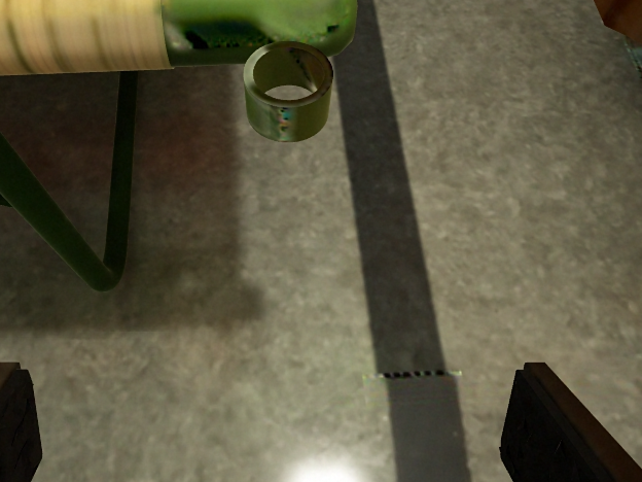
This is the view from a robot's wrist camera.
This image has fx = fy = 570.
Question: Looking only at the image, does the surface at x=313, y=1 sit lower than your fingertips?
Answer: no

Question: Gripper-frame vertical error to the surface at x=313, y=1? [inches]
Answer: 3.2 inches up

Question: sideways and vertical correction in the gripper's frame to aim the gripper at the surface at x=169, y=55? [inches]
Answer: 1.7 inches to the left; 2.3 inches up

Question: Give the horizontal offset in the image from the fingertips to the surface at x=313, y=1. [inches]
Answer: 0.8 inches to the right

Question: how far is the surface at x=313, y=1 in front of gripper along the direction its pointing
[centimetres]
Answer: 16.9 centimetres

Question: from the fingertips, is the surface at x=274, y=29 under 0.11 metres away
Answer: no

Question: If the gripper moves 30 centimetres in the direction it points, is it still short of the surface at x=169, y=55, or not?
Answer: no

